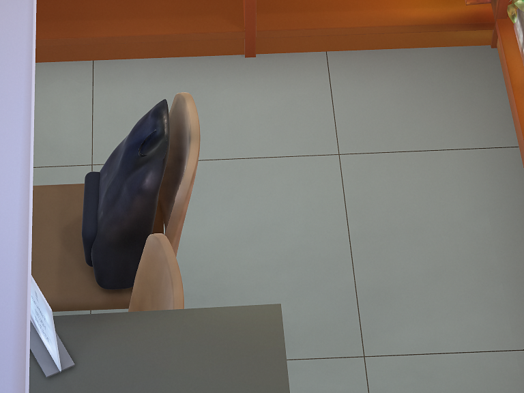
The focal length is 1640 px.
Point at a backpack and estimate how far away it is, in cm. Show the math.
Pixel: (123, 196)
Endpoints: (101, 287), (135, 123)
Size in the image = √((135 - 101)² + (287 - 123)²) = 167 px
True size ≈ 44.1 cm
Depth = focal length · true size / size in the image = 1640 · 44.1 / 167 = 433.1 cm
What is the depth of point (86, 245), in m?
4.304
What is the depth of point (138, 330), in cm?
340.7
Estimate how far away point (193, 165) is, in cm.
409.1
